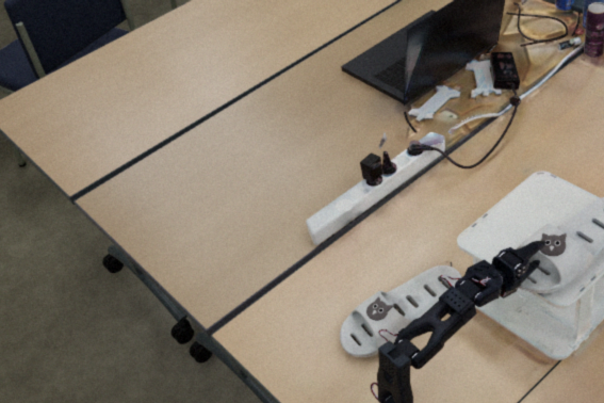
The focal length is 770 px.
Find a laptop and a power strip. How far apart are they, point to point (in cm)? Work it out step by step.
Laptop: at (451, 28), depth ≈ 186.8 cm
Power strip: at (392, 173), depth ≈ 170.9 cm
Offset in the image plane ≈ 39.0 cm
Depth offset = 186.8 − 170.9 = 15.9 cm
Distance = √(offset in the image plane² + depth offset²) = √(39.0² + 15.9²) = 42.1 cm
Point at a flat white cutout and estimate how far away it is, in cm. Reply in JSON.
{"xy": [477, 69], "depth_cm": 200.5}
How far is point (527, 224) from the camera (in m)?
1.398
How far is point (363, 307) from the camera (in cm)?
145.7
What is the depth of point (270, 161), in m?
1.851
